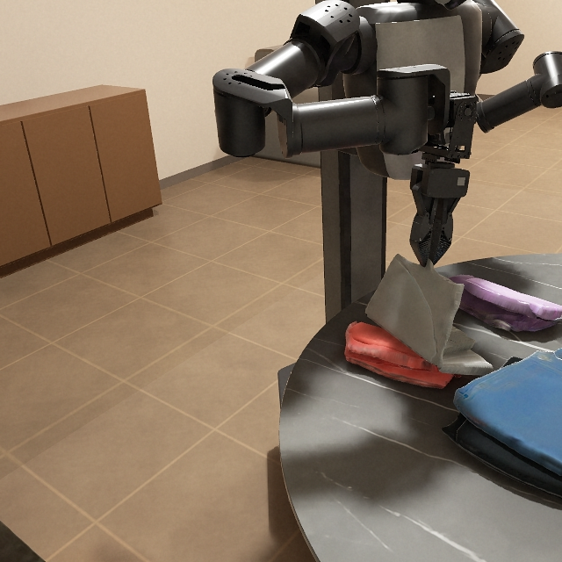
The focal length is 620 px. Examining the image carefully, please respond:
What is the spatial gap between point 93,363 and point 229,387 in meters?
0.626

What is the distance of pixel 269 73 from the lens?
102.6 centimetres

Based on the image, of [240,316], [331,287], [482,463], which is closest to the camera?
[482,463]

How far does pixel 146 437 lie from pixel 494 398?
4.910 feet

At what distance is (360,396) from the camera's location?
1095 mm

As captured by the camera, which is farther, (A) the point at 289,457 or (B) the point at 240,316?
(B) the point at 240,316

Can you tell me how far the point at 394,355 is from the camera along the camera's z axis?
1.113m

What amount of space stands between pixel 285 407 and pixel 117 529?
1.031 meters

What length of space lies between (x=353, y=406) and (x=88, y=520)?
1171 mm

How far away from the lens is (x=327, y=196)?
62.07 inches

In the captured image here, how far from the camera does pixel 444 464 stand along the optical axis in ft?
3.072

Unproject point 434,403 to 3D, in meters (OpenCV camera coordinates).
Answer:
(0.262, 0.209, 1.067)

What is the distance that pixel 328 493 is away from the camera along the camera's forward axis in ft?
2.951

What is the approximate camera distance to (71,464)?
2.087 m

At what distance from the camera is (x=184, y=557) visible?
5.673ft

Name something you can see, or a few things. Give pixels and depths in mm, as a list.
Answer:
- purple drawstring shorts [499,311]: 1284 mm
- grey shorts [421,304]: 1088 mm

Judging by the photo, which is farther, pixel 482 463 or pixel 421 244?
pixel 421 244

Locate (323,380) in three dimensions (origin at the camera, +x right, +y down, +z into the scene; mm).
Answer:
(78, 183, 1143)
